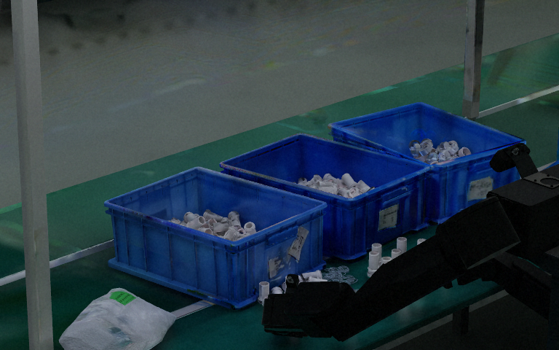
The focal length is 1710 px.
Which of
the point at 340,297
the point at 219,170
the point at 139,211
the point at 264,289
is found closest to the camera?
the point at 340,297

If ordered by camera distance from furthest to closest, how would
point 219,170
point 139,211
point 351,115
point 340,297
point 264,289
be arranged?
point 351,115
point 219,170
point 139,211
point 264,289
point 340,297

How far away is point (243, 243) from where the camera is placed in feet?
13.336

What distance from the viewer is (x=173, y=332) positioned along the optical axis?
3.999 m

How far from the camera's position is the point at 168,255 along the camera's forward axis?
4.232 metres

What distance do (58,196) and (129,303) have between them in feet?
3.037

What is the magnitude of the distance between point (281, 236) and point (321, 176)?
0.645 m

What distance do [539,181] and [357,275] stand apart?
0.906 metres

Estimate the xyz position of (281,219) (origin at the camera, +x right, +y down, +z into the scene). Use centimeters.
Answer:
(0.5, 11.5, 439.3)

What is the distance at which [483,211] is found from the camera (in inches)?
131.73

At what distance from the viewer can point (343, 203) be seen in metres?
4.323

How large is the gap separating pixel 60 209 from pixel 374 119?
956 millimetres

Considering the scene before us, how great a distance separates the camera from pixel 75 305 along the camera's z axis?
417.1 centimetres

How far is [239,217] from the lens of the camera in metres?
4.493

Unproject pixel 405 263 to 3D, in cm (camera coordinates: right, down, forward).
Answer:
(25.5, 17.9, 345.2)

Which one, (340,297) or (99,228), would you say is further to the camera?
(99,228)

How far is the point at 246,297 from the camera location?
4.132 meters

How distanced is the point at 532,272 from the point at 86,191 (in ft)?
4.811

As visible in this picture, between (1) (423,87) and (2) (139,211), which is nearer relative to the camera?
(2) (139,211)

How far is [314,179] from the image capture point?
15.577ft

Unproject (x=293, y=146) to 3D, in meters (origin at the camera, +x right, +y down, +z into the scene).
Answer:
(0.040, -0.079, 4.790)

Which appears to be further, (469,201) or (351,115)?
(351,115)

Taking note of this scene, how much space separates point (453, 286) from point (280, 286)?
17.01 inches
